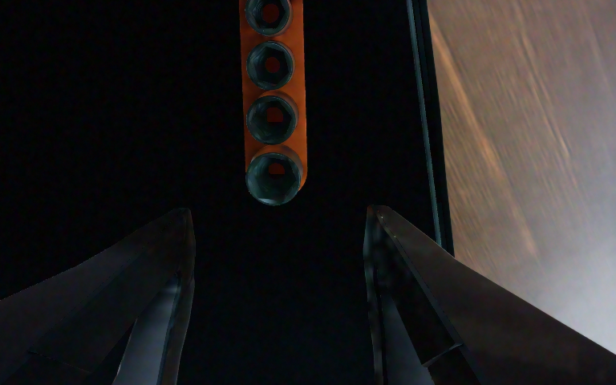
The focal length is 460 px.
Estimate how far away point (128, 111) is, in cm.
15.1
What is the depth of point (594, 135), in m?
0.24
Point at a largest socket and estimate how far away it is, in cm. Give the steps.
Location: (282, 155)
Edges: (266, 204), (281, 145)
Size in pixels = √((281 − 266)² + (204 − 145)²) = 61 px
Physical size ≈ 1.8 cm
Depth = focal length × physical size ÷ size in pixels = 460 × 1.8 ÷ 61 = 13.6 cm
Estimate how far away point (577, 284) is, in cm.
27.2
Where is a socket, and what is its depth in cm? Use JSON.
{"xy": [277, 98], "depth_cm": 12.1}
